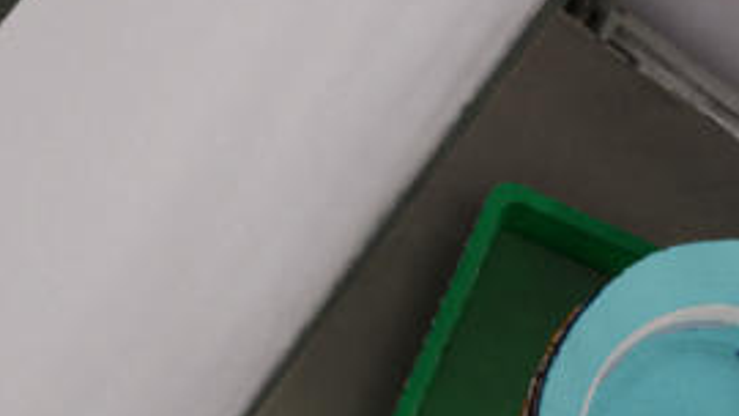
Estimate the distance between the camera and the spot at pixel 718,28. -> 1.30 m
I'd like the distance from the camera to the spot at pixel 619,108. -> 1.30 m
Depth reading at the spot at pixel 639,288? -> 1.08 m
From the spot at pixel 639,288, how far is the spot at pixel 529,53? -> 0.27 m
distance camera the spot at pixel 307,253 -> 1.01 m
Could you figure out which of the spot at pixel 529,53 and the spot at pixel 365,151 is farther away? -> the spot at pixel 529,53
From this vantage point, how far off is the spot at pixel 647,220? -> 1.28 m
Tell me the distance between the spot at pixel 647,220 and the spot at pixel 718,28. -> 0.15 m
